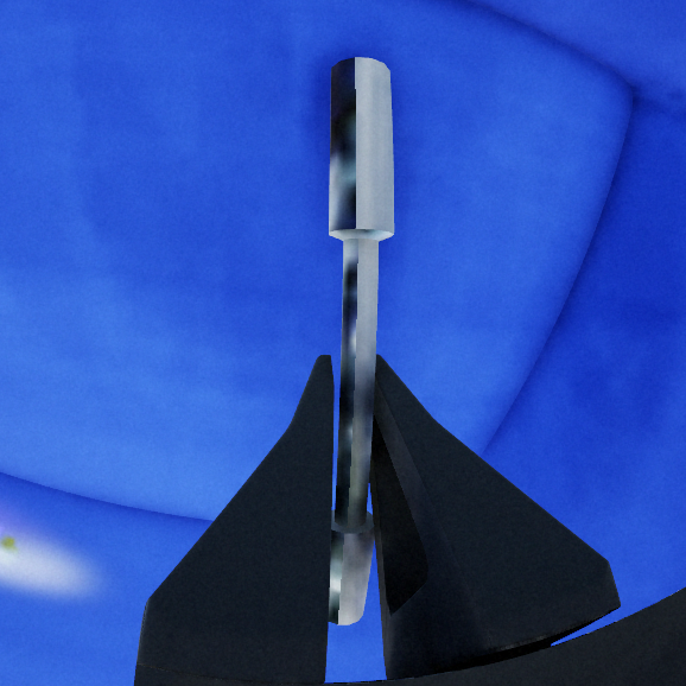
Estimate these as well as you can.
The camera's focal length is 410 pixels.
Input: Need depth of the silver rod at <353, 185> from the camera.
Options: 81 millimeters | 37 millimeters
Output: 81 millimeters
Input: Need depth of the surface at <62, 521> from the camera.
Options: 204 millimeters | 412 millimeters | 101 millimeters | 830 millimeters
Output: 204 millimeters
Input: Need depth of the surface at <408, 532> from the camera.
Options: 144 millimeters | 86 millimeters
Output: 86 millimeters
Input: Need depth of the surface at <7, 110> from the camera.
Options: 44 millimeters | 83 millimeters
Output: 83 millimeters
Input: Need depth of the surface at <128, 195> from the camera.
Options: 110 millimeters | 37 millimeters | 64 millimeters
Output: 110 millimeters
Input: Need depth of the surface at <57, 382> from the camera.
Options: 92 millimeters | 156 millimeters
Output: 156 millimeters
